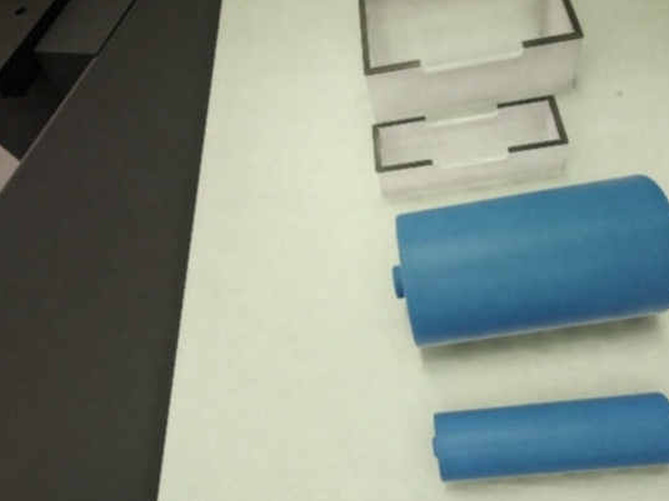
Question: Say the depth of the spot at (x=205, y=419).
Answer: roughly 13.6 cm

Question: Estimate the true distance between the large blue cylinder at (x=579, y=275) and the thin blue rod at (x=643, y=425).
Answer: roughly 3.3 cm

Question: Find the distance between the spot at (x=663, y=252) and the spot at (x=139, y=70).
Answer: roughly 21.5 cm

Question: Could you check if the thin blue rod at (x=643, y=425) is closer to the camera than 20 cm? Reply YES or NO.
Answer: YES

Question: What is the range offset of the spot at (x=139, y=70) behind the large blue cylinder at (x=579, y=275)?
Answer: roughly 12.8 cm

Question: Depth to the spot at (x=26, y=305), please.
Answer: roughly 17.9 cm

